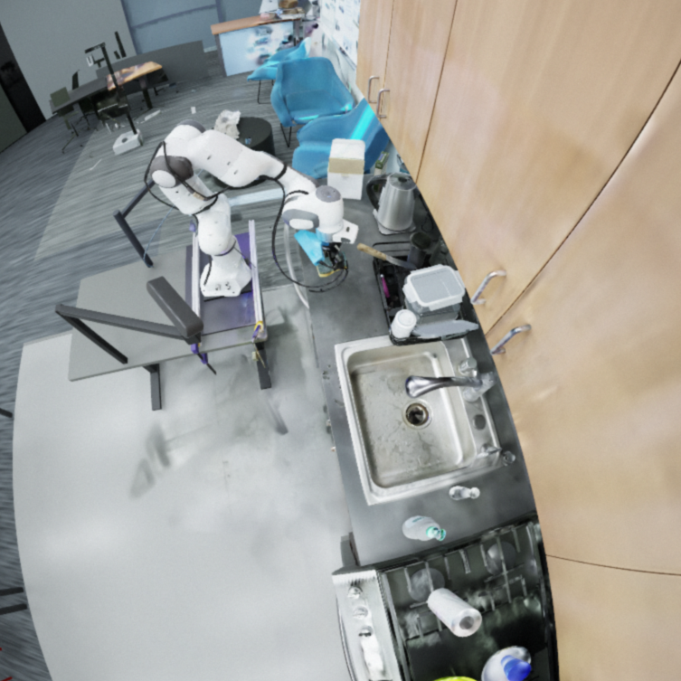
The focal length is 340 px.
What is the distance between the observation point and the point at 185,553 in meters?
1.559

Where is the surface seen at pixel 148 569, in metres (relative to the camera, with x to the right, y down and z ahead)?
(-1.141, 1.365, 1.490)

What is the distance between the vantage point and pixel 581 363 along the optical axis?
38.1 cm

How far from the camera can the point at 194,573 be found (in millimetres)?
1513

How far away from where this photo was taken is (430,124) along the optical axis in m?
0.653

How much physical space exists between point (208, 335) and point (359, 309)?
1.952 feet

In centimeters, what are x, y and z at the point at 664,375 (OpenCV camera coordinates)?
(34.2, 3.7, 24.5)

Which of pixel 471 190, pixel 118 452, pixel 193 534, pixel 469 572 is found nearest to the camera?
pixel 471 190

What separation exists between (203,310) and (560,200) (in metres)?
1.268

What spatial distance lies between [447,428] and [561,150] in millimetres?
1045

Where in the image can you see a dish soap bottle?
(415, 526)

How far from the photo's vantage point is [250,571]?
5.081ft

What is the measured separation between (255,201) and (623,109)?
2795 millimetres

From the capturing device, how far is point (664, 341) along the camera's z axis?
24.2cm

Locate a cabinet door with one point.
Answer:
(412,113)

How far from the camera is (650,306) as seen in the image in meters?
0.255

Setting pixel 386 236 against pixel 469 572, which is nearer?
pixel 469 572

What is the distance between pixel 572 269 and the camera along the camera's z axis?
14.67 inches

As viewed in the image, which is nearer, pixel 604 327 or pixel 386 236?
pixel 604 327
